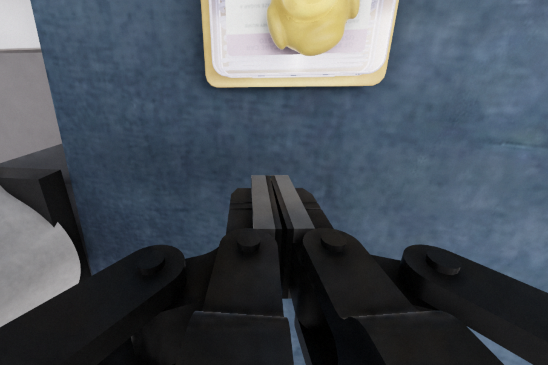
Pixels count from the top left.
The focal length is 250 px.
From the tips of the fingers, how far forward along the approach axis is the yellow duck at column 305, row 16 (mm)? 32
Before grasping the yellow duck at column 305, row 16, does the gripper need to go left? Nope.
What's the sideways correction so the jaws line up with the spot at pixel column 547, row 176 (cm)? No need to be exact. 21 right
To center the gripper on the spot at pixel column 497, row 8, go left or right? right
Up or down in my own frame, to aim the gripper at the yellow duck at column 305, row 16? up
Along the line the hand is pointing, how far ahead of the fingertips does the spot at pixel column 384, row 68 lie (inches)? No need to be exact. 3
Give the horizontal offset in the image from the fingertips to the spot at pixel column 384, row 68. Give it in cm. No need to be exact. 7 right
